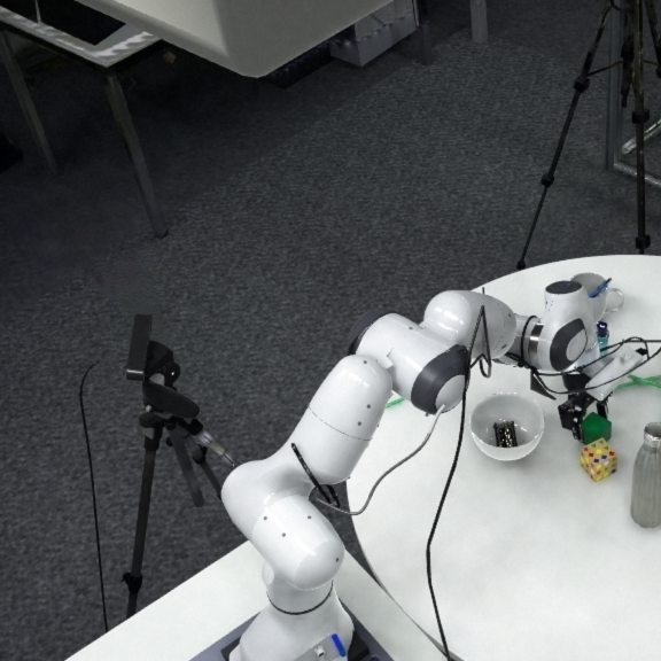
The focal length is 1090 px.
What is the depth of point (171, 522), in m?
3.115
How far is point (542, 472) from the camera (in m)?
2.203
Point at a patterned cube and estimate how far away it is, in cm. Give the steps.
Location: (597, 466)
Endpoints: (582, 468), (615, 451)
Size in pixels = √((615 − 582)² + (468 − 451)²) = 37 px
Real size ≈ 7.8 cm
Depth = focal length × real size ÷ size in pixels = 1090 × 7.8 ÷ 37 = 229.8 cm
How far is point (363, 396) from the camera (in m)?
1.628
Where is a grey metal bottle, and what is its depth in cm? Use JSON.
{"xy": [658, 467], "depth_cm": 195.6}
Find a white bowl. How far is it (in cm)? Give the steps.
Location: (533, 420)
Endpoints: (469, 426), (543, 426)
Size in pixels = 543 − 469 = 74 px
Real size ≈ 15.1 cm
Depth = focal length × real size ÷ size in pixels = 1090 × 15.1 ÷ 74 = 222.4 cm
